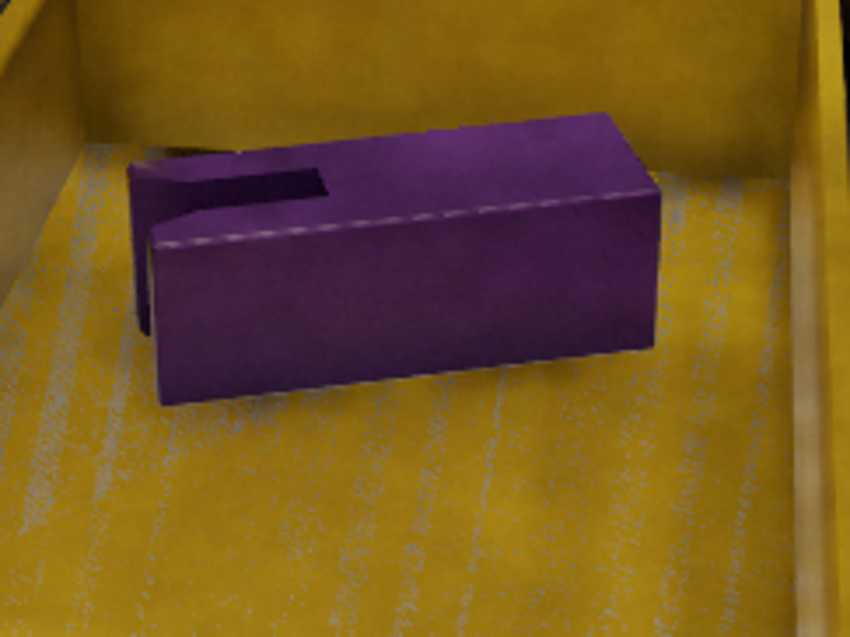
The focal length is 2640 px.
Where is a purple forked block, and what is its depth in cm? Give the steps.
Pixel: (550, 236)
Endpoints: (133, 286), (660, 228)
Span in pixels = √((660 - 133)² + (286 - 228)²) = 530 px
Physical span ≈ 4.3 cm
Distance from the camera = focal length × physical span / span in pixels = 2640 × 4.3 / 530 = 21.4 cm
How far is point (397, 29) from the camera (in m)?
0.24
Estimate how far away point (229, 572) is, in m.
0.19
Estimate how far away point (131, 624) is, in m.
0.18
